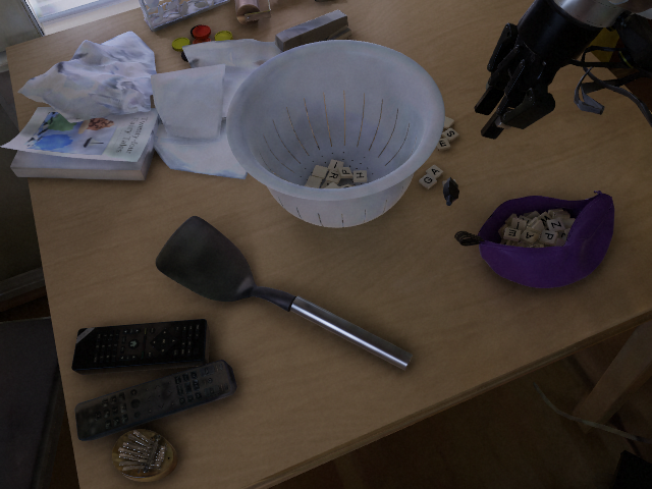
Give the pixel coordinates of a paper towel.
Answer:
(192,113)

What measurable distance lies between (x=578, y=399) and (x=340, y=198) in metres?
1.041

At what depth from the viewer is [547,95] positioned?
0.666m

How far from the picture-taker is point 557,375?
1.493m

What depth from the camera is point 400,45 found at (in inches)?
41.76

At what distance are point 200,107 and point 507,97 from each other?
488mm

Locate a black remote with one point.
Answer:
[157,346]

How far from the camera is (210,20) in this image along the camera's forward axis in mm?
1134

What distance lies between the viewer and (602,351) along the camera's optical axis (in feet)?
4.976

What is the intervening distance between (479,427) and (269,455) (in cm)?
87.2

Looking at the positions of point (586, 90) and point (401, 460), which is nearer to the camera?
point (586, 90)

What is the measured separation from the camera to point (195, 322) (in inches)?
30.13

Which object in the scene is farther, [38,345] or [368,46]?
[38,345]

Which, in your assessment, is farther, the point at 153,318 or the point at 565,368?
the point at 565,368

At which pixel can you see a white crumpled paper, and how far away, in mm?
(128, 70), 1051 mm

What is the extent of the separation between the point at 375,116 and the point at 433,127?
0.546 feet

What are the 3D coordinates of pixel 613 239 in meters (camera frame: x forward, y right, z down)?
(0.820, 0.378, -0.006)

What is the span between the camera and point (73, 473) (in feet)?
4.757

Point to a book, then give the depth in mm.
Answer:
(85, 146), 930 mm

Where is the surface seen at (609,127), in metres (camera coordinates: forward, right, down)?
(0.926, 0.421, -0.173)

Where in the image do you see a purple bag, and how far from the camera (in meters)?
[583, 239], 0.745 meters

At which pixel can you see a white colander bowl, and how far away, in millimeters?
(268, 93), 825 millimeters

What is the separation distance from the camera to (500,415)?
1451mm
